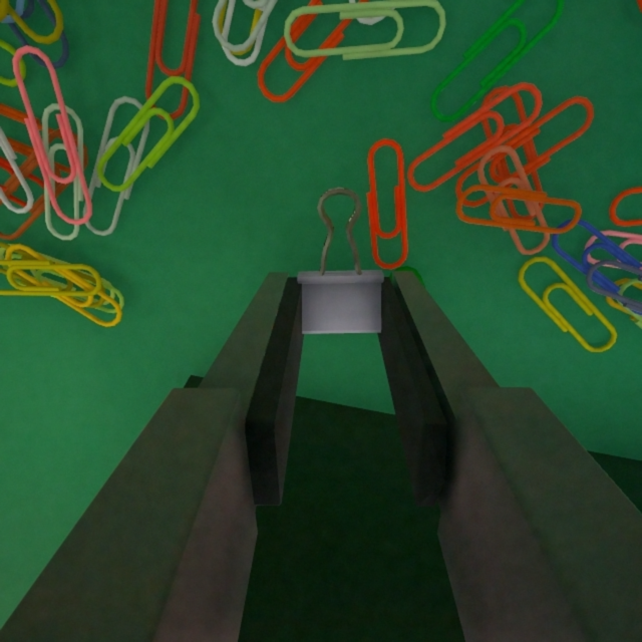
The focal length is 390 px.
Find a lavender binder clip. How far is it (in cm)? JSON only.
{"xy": [329, 308], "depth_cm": 7.7}
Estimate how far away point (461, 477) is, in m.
0.037
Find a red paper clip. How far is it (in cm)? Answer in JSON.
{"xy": [474, 155], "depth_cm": 7.9}
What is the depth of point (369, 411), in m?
0.109
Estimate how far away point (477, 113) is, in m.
0.075
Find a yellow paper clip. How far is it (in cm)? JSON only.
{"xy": [558, 321], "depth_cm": 9.5}
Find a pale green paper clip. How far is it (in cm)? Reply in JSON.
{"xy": [359, 7], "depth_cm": 6.8}
